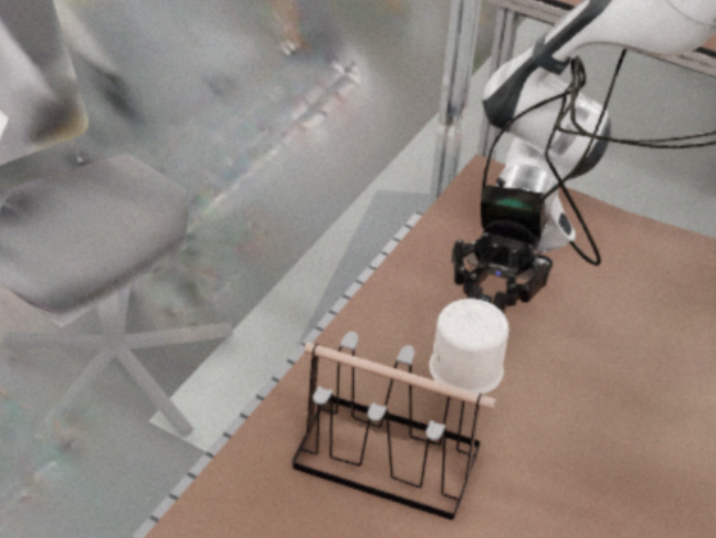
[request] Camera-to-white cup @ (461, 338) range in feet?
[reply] 4.3 ft
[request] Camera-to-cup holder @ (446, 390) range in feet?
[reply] 4.3 ft
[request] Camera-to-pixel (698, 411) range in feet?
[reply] 5.1 ft
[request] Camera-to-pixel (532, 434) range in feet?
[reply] 4.9 ft
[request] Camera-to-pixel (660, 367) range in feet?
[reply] 5.3 ft
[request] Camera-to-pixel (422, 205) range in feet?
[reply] 9.9 ft
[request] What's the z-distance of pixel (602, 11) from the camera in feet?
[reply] 4.4 ft
